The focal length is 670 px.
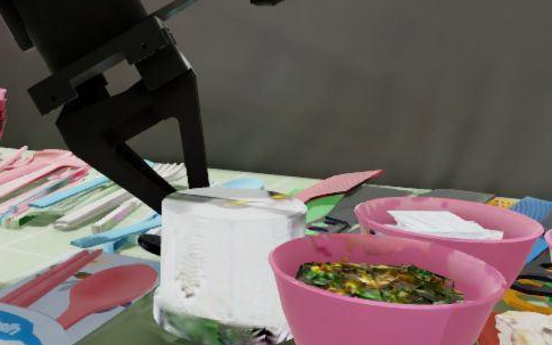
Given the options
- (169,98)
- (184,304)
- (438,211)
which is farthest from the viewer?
(438,211)

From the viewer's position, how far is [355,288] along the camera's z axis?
23.5cm

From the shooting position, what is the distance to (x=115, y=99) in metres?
0.302

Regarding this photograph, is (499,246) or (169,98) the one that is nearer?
(499,246)

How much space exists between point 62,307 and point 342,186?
0.970 feet

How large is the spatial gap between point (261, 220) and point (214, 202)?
0.032m

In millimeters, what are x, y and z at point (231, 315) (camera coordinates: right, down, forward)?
(-18, 57, 267)

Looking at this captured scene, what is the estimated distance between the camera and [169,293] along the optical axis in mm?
278

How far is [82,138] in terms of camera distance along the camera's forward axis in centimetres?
30.3

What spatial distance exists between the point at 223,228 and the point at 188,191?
0.050m

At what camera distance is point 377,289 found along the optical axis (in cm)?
24.0

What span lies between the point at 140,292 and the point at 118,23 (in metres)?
0.123

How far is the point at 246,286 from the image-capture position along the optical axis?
0.872ft

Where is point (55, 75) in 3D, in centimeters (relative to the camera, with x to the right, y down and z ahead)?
(-9.4, -4.2, 27.8)

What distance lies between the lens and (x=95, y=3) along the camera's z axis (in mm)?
299

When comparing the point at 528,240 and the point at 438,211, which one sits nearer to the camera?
the point at 528,240

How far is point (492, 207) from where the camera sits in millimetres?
340
